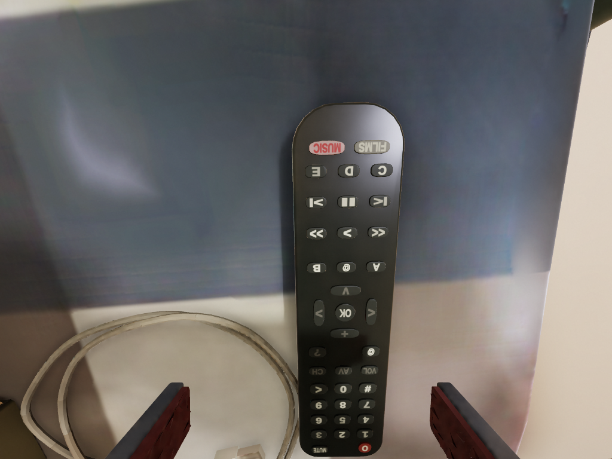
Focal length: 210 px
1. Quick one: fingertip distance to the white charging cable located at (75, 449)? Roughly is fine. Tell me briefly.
21 cm, roughly.
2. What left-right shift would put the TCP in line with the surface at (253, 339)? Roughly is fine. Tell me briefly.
That's 4 cm left.
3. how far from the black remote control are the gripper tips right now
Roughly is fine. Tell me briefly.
Looks like 6 cm.
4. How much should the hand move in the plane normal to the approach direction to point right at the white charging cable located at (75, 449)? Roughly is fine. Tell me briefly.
Move 17 cm left and 10 cm down.
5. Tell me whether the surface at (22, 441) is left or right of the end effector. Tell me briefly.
Left, as far as I can tell.
